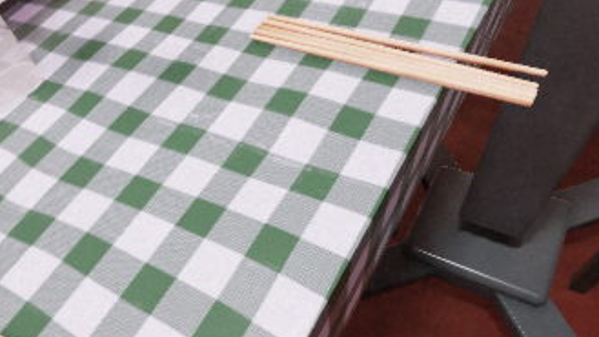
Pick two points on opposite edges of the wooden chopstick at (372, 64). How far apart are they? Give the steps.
True size ≈ 23.9 cm
Endpoints: (249, 36), (532, 101)
Apparent size = sqrt((532 - 249)^2 + (101 - 36)^2) = 290 px
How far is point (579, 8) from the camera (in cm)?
45.5
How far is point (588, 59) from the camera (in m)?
0.49
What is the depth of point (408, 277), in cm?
87.8
